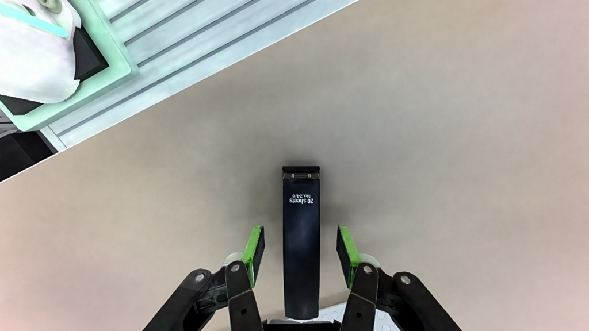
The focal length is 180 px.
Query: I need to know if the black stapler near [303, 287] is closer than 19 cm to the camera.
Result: Yes
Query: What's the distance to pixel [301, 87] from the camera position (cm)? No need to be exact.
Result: 14 cm
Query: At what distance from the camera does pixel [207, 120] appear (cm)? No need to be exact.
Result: 15 cm
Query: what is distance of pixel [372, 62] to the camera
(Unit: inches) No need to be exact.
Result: 5 in
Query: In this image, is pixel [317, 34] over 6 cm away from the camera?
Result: Yes
